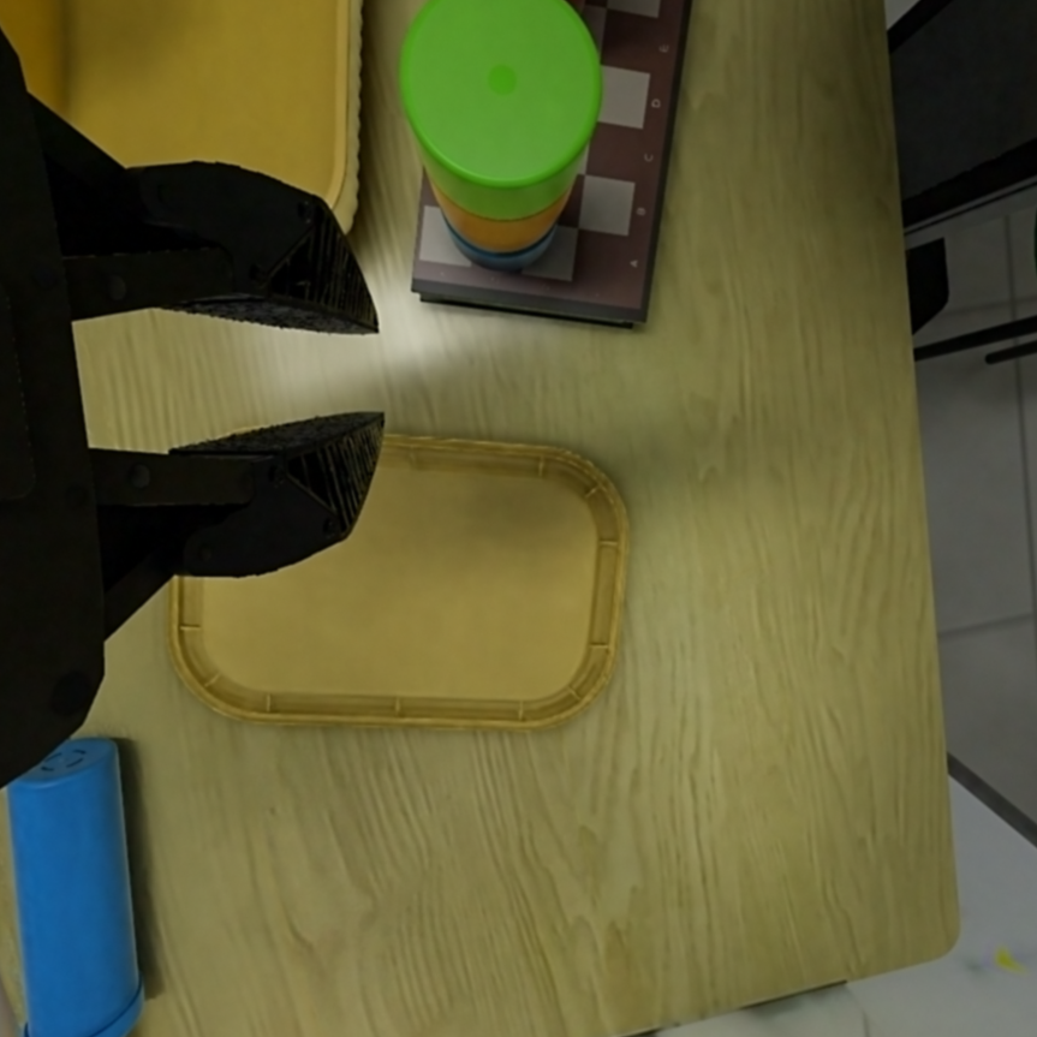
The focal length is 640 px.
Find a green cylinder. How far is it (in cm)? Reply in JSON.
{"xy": [506, 53], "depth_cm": 17.0}
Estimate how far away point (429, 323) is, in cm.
35.7
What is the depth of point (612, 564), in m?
0.383
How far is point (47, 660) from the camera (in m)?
0.069
